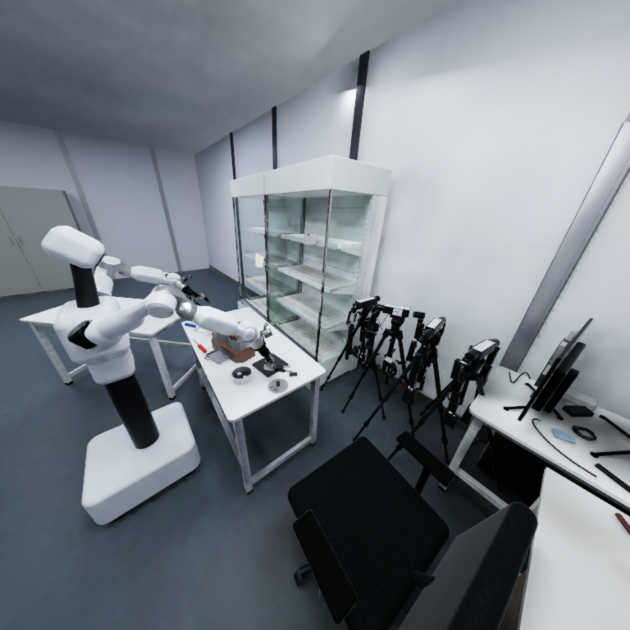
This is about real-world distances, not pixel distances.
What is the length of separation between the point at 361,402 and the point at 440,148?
6.930 feet

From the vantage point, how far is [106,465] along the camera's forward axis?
121.4 centimetres

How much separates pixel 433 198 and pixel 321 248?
1065 millimetres

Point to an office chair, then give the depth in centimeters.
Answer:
(381, 515), 90.4 centimeters

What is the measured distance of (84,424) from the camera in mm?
1710

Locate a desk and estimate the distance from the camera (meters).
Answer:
[493,415], 1.080 meters

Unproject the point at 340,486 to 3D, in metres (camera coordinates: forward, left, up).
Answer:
(0.993, -0.120, -0.799)

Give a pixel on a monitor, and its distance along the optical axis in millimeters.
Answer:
(555, 381), 913 millimeters

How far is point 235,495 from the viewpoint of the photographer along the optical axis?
52.02 inches

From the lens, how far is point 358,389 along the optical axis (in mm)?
2171

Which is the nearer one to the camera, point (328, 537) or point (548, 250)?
point (328, 537)

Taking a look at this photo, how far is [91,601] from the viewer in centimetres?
95.0

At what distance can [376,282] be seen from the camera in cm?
213.4

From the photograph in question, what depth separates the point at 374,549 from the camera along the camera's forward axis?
2.664 feet

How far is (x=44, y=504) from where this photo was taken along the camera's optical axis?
1.25 meters

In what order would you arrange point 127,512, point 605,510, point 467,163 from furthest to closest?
point 467,163
point 127,512
point 605,510

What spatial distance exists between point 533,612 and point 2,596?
2.05m

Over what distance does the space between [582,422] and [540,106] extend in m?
1.65

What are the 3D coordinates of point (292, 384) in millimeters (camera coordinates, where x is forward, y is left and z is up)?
(1206, 127, -391)

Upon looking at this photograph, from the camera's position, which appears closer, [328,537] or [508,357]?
[328,537]
